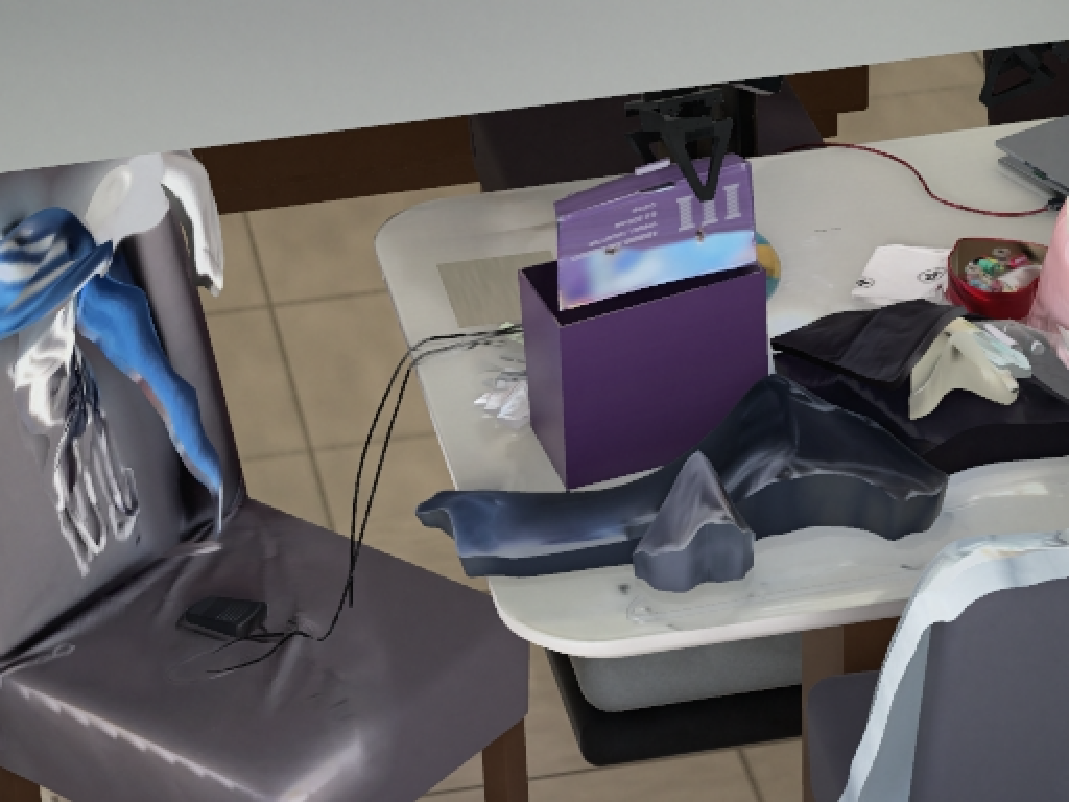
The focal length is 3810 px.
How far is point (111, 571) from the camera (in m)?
4.162
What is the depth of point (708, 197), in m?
3.598
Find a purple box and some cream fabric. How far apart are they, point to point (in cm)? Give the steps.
Purple box: at (612, 402), depth ~ 366.9 cm
Cream fabric: at (946, 354), depth ~ 369.2 cm
Gap across the image ~ 32.8 cm
Depth gap = 369.2 - 366.9 = 2.3 cm
Total distance = sqrt(gap across the image**2 + depth gap**2) = sqrt(32.8**2 + 2.3**2) = 32.9 cm
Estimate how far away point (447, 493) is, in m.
3.692
